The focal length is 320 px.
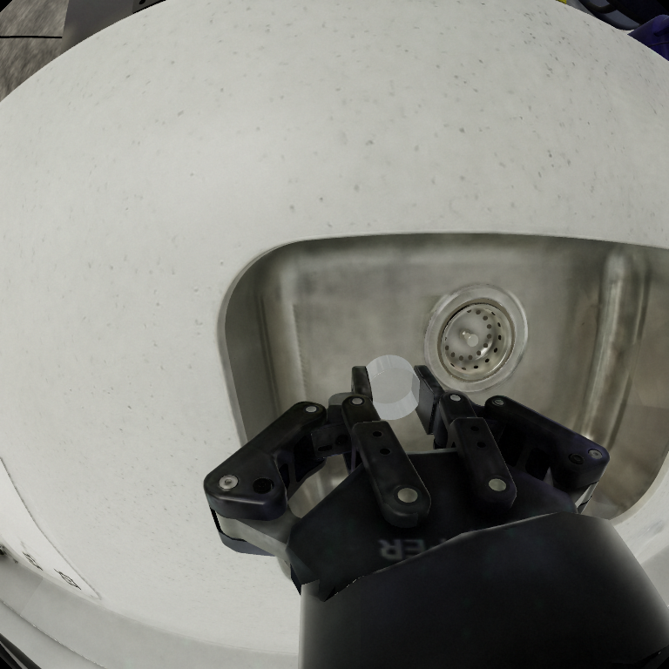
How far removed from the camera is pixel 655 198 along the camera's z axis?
0.357ft

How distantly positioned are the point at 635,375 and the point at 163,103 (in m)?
0.469

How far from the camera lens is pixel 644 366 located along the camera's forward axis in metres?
0.233

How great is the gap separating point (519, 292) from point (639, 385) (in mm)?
191

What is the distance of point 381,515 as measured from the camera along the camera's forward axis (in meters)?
0.070

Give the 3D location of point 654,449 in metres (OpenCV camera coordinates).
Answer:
(0.345, 0.124, 0.204)

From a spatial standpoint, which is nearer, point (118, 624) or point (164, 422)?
point (164, 422)

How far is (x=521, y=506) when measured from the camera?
2.65 inches

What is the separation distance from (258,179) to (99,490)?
24.0 centimetres

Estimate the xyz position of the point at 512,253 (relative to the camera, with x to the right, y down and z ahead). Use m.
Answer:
(0.167, -0.076, 0.262)

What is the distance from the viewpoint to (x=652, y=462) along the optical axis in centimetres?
20.4

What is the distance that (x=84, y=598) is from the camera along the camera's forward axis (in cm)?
27.4

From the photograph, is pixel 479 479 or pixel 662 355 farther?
pixel 662 355

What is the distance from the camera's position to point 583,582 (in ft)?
0.078

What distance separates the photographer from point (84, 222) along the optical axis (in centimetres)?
12.1

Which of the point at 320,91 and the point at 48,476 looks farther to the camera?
the point at 48,476

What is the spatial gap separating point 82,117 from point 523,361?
413 mm
